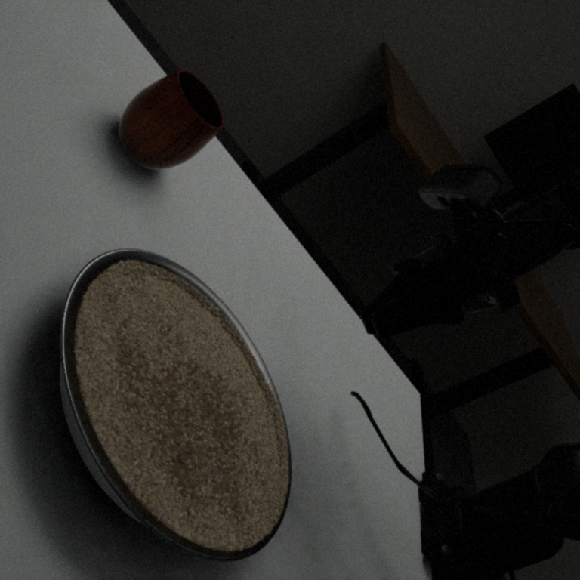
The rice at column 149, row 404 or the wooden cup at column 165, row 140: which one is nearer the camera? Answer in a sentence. Between the wooden cup at column 165, row 140 and the rice at column 149, row 404, the nearer to the camera turns out to be the rice.
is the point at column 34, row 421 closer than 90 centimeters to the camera Yes
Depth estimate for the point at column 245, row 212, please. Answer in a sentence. Along the camera's viewing axis, the point at column 245, row 212 is 82.3 centimeters out.
